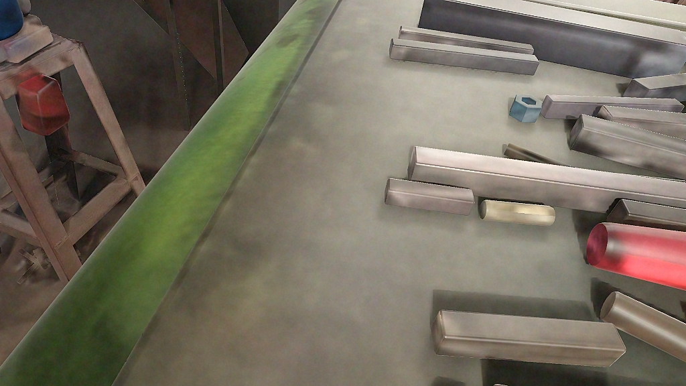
Operator: How far does the grey metal bar at [596, 133] sit from the blue-grey hexagonal nut at [519, 111]? Answer in inches. No need to be exact. Answer in a sentence.
Robot: That's roughly 1 in.
Operator: So how far is the metal offcut at [469, 342] from the spot at [161, 206]? Answer in inches. No need to be exact. Answer in a sentence.
Robot: It comes to 4 in.
Operator: What depth would a depth sensor at the camera report for the spot at [199, 127]? Answer in inches. No need to be exact. Tell me briefly.
Robot: Maybe 7 in.
Operator: Which is farther out, the blue-grey hexagonal nut at [519, 111] or the metal offcut at [469, 342]? Answer in a sentence.
Robot: That would be the blue-grey hexagonal nut.
Operator: Is the separation between the grey metal bar at [596, 133] and the camera under 4 in? Reply YES or NO.
Robot: NO
Operator: The spot at [21, 376] is how far from the camera? Answer in inches. No need to be exact. Answer in a sentence.
Robot: Its depth is about 4 in.
Operator: Let me know whether the spot at [573, 345] is farther from the camera than 2 in. Reply YES or NO.
Robot: YES
Operator: The spot at [161, 206] and the spot at [530, 332]: which of them is farther from the lens? Answer in a sentence.
Robot: The spot at [161, 206], it's more distant.
